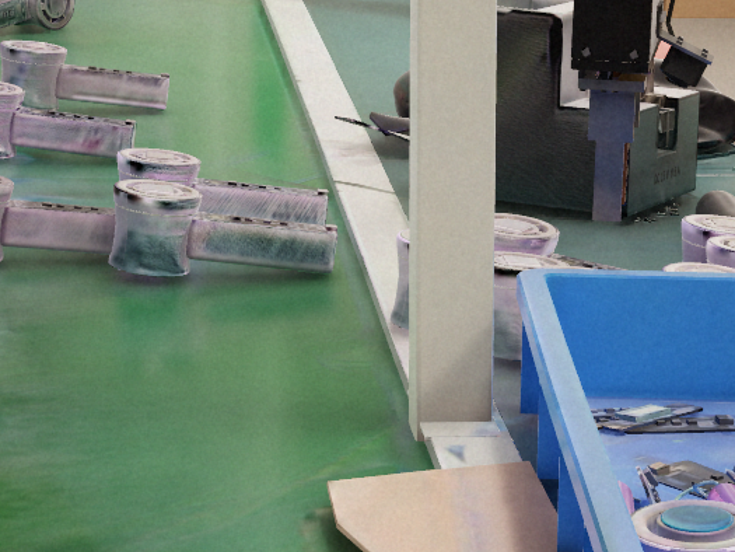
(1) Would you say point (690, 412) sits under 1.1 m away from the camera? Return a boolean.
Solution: false
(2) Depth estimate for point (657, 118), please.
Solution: I'd say 2.04 m.
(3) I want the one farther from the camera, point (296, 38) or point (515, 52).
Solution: Point (296, 38) is further away.
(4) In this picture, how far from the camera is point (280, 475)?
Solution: Its depth is about 1.45 m.
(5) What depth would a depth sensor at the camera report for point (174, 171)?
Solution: About 1.97 m from the camera.
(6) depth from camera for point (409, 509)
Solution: About 1.35 m.
